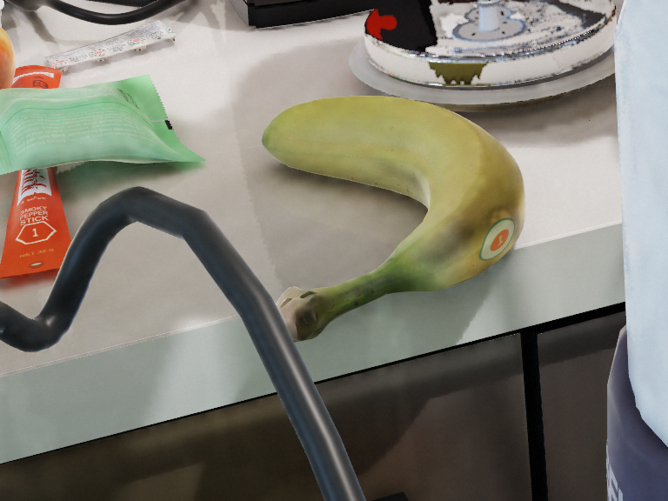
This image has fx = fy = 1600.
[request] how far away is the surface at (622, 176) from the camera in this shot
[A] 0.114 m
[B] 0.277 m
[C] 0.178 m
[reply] B
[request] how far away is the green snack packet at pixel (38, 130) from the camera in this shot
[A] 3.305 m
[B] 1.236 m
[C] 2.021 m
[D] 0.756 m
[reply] D
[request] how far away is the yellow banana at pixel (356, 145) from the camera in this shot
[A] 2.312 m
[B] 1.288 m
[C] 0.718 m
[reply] C
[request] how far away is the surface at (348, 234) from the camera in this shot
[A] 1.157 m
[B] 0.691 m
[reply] B
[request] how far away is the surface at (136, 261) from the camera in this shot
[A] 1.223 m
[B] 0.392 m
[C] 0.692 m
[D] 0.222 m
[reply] C
